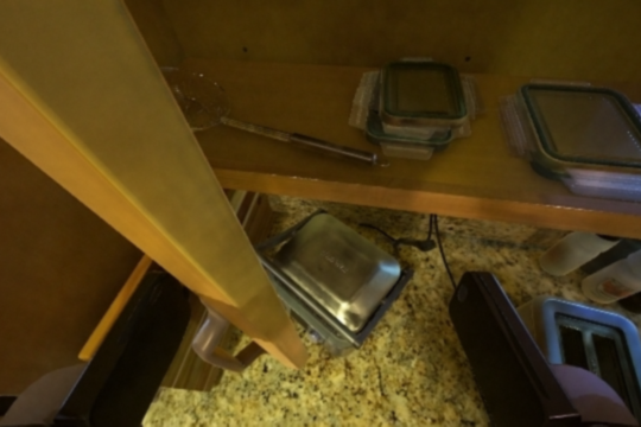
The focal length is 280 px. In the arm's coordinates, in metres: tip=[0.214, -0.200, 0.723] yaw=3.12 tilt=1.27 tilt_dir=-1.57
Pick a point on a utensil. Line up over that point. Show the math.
Utensil: pixel (299, 140)
Where the gripper would land: (335, 385)
Error right in the picture ≈ -0.039 m
Error up in the picture ≈ 0.255 m
Picture right, in the arm's axes = (cos(yaw), sin(yaw)) = (cos(3.12), sin(3.12)) = (-1.000, 0.022)
Picture up, in the arm's axes = (-sin(yaw), cos(yaw)) = (-0.022, -1.000)
Move = error right × picture right + error up × picture up = -0.039 × (-1.000, 0.022) + 0.255 × (-0.022, -1.000) = (0.033, -0.256) m
Goal = tip + move = (0.214, -0.200) + (0.033, -0.256) = (0.247, -0.456) m
Distance to move = √(0.033² + (-0.256)²) = 0.258 m
Lined up before the move (within 0.02 m)? 0.258 ≥ 0.02, so no
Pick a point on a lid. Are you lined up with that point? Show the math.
Lid: pixel (442, 91)
Where the gripper would land: (335, 385)
Error right in the picture ≈ 0.163 m
Error up in the picture ≈ 0.323 m
Picture right, in the arm's axes = (cos(yaw), sin(yaw)) = (cos(3.12), sin(3.12)) = (-1.000, 0.022)
Picture up, in the arm's axes = (-sin(yaw), cos(yaw)) = (-0.022, -1.000)
Move = error right × picture right + error up × picture up = 0.163 × (-1.000, 0.022) + 0.323 × (-0.022, -1.000) = (-0.170, -0.319) m
Goal = tip + move = (0.214, -0.200) + (-0.170, -0.319) = (0.044, -0.519) m
Distance to move = √((-0.170)² + (-0.319)²) = 0.361 m
Lined up (within 0.02 m)? 0.361 ≥ 0.02, so no
